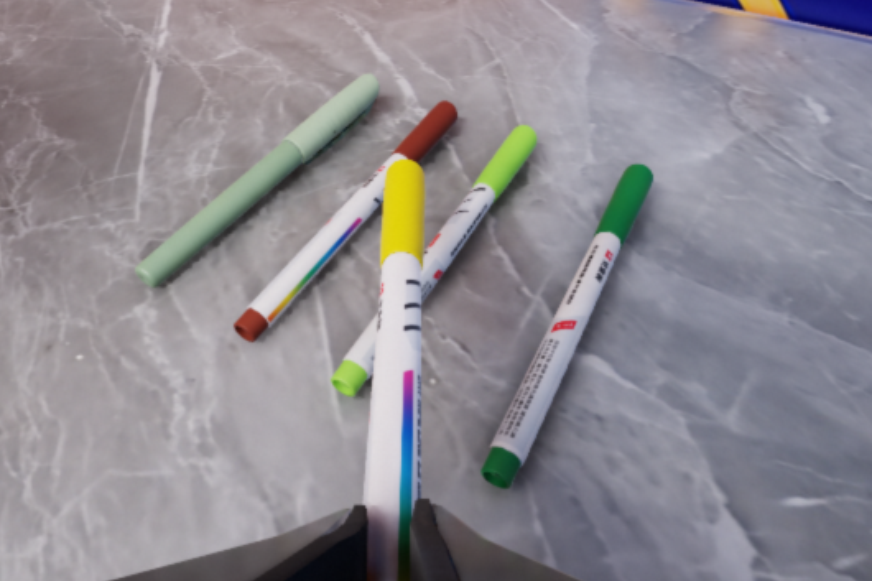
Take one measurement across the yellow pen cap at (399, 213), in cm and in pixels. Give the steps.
Actual size ≈ 1.1 cm
Edge pixels: (383, 213), (424, 215)
Size in pixels = √((424 - 383)² + (215 - 213)²) = 41 px
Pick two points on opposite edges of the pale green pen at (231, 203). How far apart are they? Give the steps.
Actual size ≈ 8.1 cm
Edge pixels: (141, 280), (297, 148)
Size in pixels = √((297 - 141)² + (280 - 148)²) = 204 px
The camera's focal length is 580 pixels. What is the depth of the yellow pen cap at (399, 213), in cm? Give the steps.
Depth = focal length × actual size / size in pixels = 580 × 1.1 / 41 = 15.6 cm
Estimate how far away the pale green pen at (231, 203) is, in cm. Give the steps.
Depth = focal length × actual size / size in pixels = 580 × 8.1 / 204 = 23.0 cm
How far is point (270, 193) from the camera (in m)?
0.24
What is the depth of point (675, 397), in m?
0.18
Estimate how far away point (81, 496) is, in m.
0.16
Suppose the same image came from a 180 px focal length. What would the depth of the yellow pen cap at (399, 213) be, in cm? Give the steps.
Depth = focal length × actual size / size in pixels = 180 × 1.1 / 41 = 4.8 cm
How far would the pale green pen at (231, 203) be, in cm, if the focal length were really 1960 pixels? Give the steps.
Depth = focal length × actual size / size in pixels = 1960 × 8.1 / 204 = 77.8 cm
